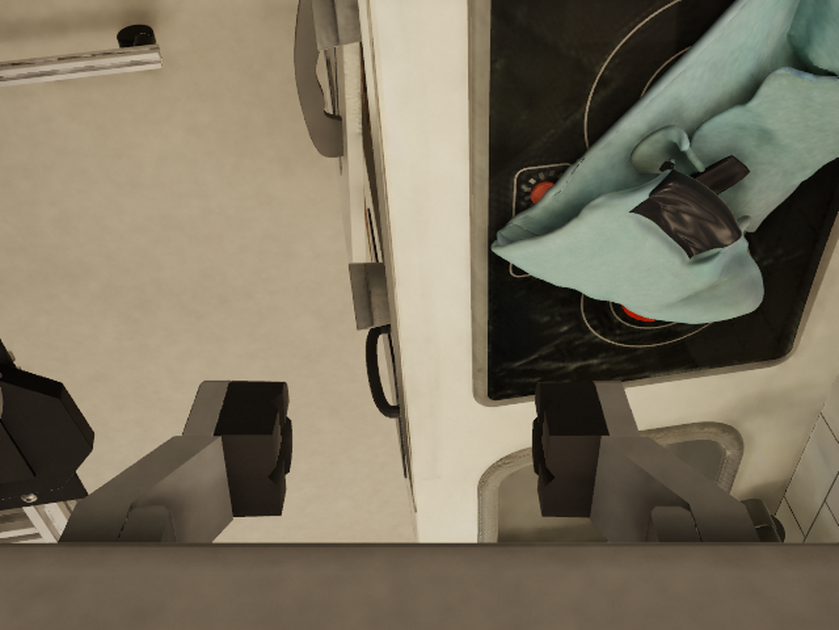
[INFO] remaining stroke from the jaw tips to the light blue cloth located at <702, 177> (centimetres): 24.6
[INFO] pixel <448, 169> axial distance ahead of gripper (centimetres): 24.9
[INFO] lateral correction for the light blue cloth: right
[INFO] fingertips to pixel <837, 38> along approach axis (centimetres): 22.2
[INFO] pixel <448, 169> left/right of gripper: right
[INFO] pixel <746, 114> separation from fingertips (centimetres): 28.2
